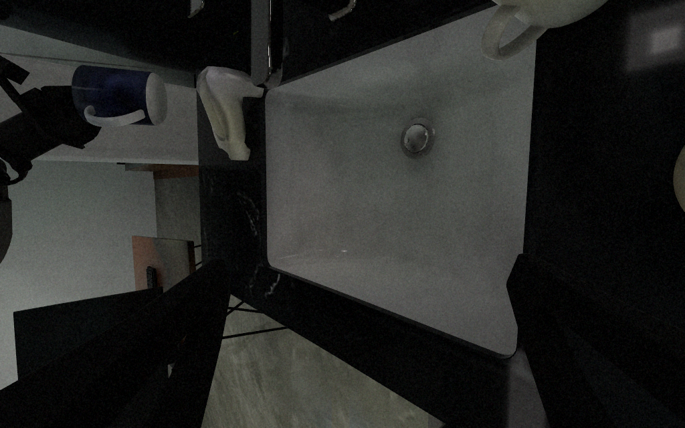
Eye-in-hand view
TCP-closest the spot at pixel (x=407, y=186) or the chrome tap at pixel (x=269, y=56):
chrome tap at pixel (x=269, y=56)
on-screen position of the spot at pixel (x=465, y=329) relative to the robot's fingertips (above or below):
below
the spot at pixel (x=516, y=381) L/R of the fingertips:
right
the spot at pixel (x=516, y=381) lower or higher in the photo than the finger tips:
lower
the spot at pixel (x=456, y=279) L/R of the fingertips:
right
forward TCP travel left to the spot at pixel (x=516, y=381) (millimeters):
67
